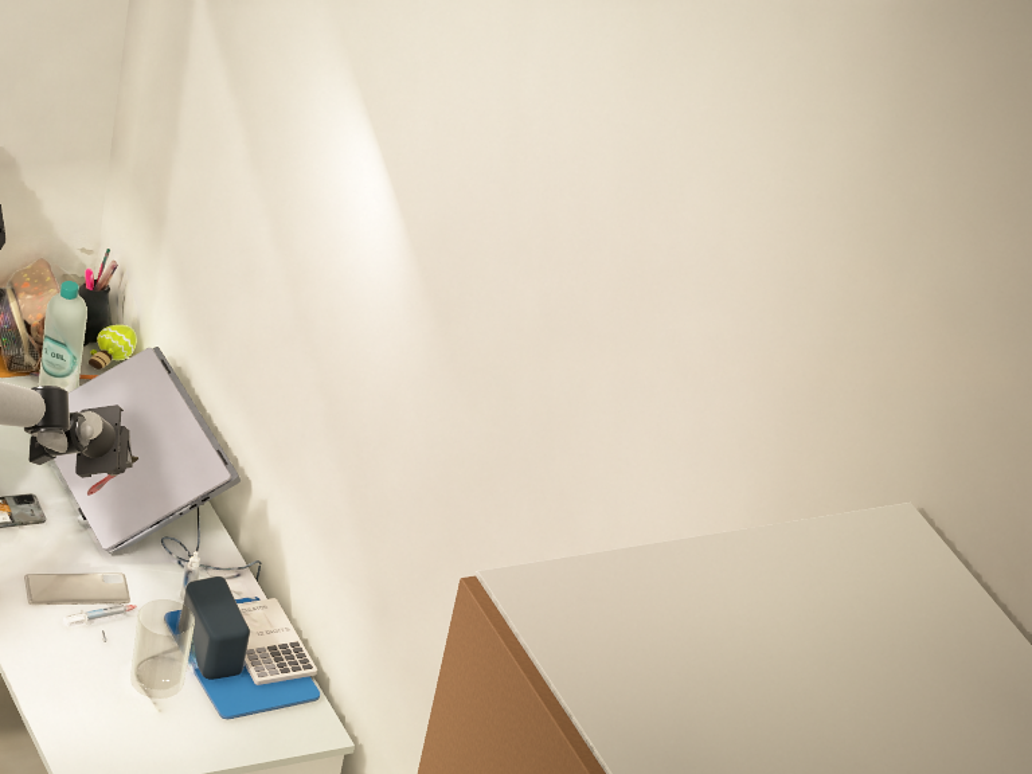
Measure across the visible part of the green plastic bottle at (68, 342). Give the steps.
Actual span: about 6.6 cm
Edges: (43, 340), (83, 344)
Span in the image = sqrt((83 - 43)^2 + (344 - 340)^2) = 40 px
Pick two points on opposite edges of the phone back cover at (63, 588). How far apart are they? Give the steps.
Actual span: about 15.6 cm
Edges: (25, 588), (128, 588)
Span in the image = 128 - 25 = 103 px
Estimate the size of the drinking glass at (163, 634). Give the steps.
Actual span: about 14.7 cm
Edges: (156, 698), (168, 599)
Span in the image = sqrt((168 - 156)^2 + (698 - 599)^2) = 100 px
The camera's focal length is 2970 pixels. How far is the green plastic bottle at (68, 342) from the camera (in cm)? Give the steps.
Depth = focal length * actual span / span in the image = 2970 * 6.6 / 40 = 490.1 cm
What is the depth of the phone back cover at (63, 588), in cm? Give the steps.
Depth = focal length * actual span / span in the image = 2970 * 15.6 / 103 = 449.8 cm
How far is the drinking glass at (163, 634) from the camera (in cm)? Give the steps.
Depth = focal length * actual span / span in the image = 2970 * 14.7 / 100 = 436.6 cm
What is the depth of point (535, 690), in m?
2.681
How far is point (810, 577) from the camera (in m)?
2.887
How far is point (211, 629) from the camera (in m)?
4.370
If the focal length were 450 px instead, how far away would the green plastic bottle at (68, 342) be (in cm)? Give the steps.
Depth = focal length * actual span / span in the image = 450 * 6.6 / 40 = 74.2 cm
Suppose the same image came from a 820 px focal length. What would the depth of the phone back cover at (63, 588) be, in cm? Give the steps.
Depth = focal length * actual span / span in the image = 820 * 15.6 / 103 = 124.2 cm
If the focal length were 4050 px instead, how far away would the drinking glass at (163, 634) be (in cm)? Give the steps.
Depth = focal length * actual span / span in the image = 4050 * 14.7 / 100 = 595.4 cm
